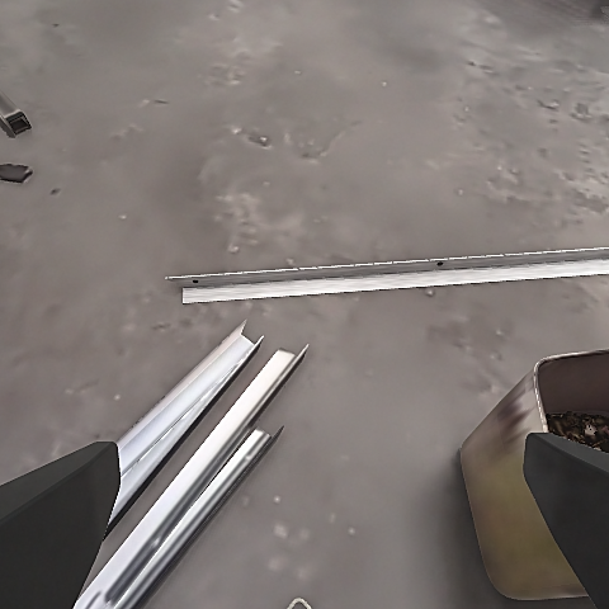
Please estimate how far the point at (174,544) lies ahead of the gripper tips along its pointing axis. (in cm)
22.7 centimetres
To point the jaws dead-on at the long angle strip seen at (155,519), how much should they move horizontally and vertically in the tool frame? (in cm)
10.7 centimetres left; 18.1 centimetres down
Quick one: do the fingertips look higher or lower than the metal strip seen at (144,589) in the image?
higher
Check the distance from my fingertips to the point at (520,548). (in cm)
24.4 centimetres
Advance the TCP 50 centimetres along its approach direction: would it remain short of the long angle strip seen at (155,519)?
no
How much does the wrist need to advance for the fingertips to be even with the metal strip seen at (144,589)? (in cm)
20.8 centimetres
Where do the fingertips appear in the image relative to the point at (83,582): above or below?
above
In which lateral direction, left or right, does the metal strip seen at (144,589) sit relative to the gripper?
left
